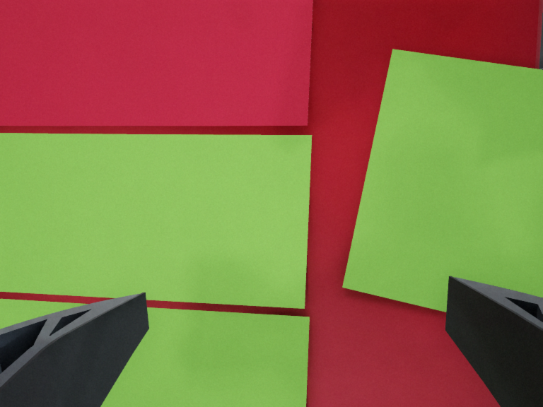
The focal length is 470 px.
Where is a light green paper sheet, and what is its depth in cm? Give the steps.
Location: (130, 229)
Endpoints: (154, 300), (155, 134)
Size in pixels = sqrt((155 - 154)^2 + (300 - 134)^2) = 166 px
Physical size: about 7.4 cm
Distance from the camera = focal length * physical size / size in pixels = 470 * 7.4 / 166 = 21.0 cm
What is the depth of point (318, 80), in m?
0.21
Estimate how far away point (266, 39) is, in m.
0.22
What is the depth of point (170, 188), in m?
0.21
